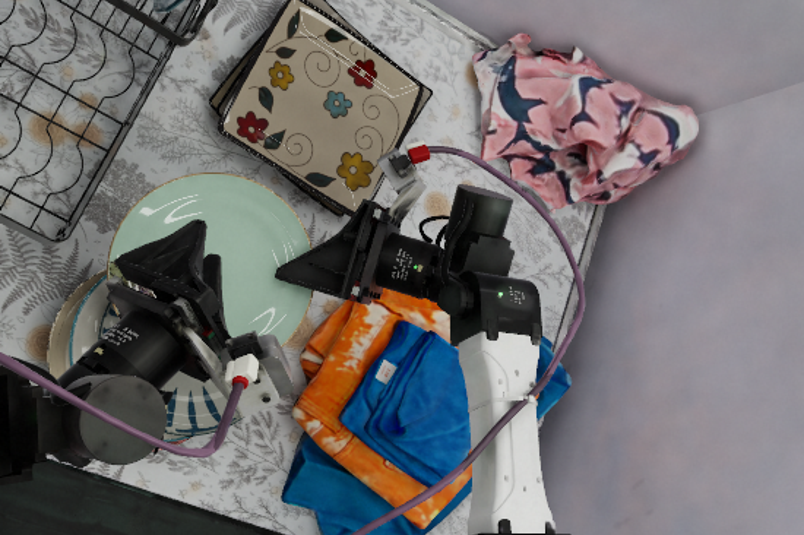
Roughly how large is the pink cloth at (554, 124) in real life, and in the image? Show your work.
Physical span ≈ 30.0 cm
Edge pixels: (478, 84), (654, 178)
Span in pixels = √((654 − 478)² + (178 − 84)²) = 200 px
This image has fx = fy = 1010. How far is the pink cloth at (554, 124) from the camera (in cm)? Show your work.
Depth = focal length × physical span ÷ span in pixels = 1010 × 30.0 ÷ 200 = 151.5 cm
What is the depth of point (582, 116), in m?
1.35
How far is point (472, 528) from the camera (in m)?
0.87
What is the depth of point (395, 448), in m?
1.23
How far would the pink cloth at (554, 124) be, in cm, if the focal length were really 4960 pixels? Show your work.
Depth = focal length × physical span ÷ span in pixels = 4960 × 30.0 ÷ 200 = 744.0 cm
